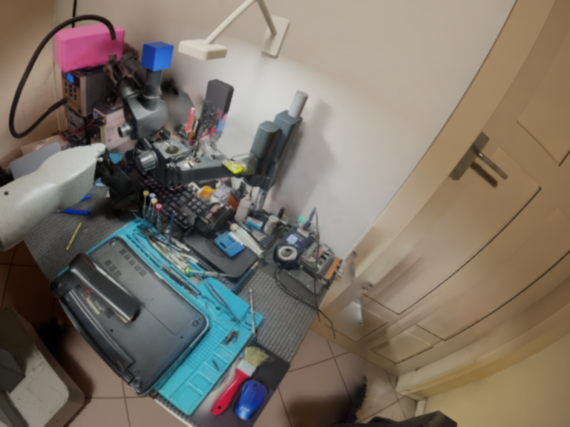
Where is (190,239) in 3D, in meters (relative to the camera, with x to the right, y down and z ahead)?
(-0.255, 0.071, 0.684)

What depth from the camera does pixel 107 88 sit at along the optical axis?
65.0 centimetres

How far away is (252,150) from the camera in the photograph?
1.932 ft

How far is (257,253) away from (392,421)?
0.774 meters

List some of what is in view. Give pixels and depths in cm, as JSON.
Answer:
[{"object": "black stereo microscope", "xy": [139, 93], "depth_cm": 55.3}, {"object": "black laptop", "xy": [151, 328], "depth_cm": 47.7}, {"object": "long dark rounded bar", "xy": [88, 278], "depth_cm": 46.5}, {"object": "electronic bench equipment", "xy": [81, 96], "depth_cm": 59.7}]

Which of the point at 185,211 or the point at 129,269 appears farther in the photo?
the point at 185,211

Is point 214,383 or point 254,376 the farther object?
point 254,376

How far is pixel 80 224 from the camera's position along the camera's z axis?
59.3cm

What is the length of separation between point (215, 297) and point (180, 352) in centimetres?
16.5

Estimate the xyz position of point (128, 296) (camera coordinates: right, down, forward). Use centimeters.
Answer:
(-33.8, 18.0, 48.4)

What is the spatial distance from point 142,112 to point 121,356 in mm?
540

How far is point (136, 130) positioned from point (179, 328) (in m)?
0.468

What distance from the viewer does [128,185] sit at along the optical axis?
24.18 inches

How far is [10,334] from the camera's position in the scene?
1.872ft

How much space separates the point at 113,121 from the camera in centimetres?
70.0

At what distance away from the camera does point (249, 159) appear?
23.88 inches

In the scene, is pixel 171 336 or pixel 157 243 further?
pixel 157 243

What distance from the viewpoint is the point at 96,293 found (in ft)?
1.526
